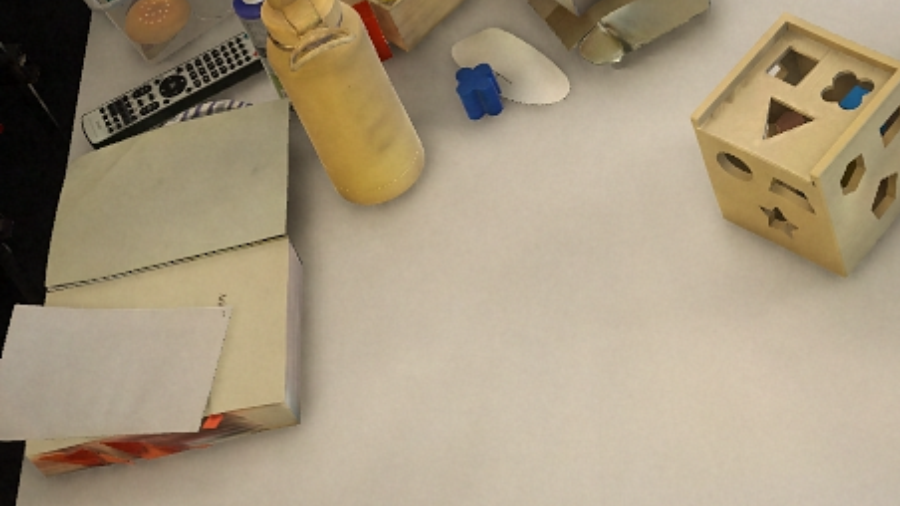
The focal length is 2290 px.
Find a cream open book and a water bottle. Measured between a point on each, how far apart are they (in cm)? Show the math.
Cream open book: at (229, 162), depth ≈ 220.3 cm
Water bottle: at (347, 130), depth ≈ 209.8 cm
Difference in the image plane ≈ 13.0 cm
Depth difference = 220.3 - 209.8 = 10.5 cm
Straight-line distance = sqrt(difference in the image plane^2 + depth difference^2) = sqrt(13.0^2 + 10.5^2) = 16.7 cm
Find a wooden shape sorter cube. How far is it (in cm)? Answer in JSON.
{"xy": [831, 242], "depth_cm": 195.6}
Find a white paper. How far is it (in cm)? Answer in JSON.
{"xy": [70, 393], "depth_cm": 206.6}
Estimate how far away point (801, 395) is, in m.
1.927
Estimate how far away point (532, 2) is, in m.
2.254
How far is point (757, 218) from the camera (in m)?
2.020
